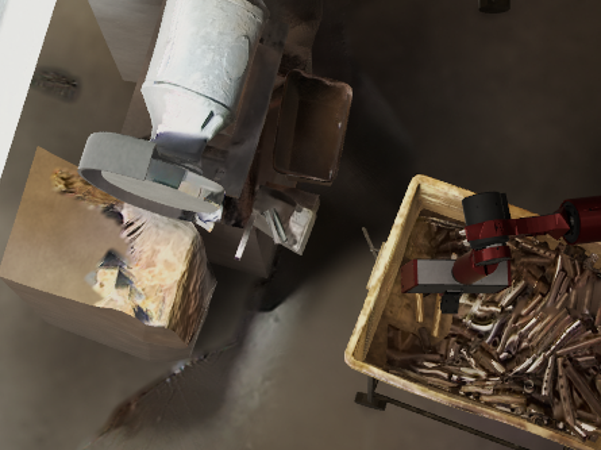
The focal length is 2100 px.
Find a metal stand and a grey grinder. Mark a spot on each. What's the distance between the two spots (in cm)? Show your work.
Metal stand: pixel (484, 4), depth ≈ 425.3 cm
Grey grinder: pixel (204, 33), depth ≈ 333.0 cm
Difference across the image ≈ 62.9 cm
Depth difference = 425.3 − 333.0 = 92.3 cm
Distance = √(difference across the image² + depth difference²) = √(62.9² + 92.3²) = 111.7 cm
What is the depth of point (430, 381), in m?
3.526
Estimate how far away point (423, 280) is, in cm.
330.2
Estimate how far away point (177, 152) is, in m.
3.346
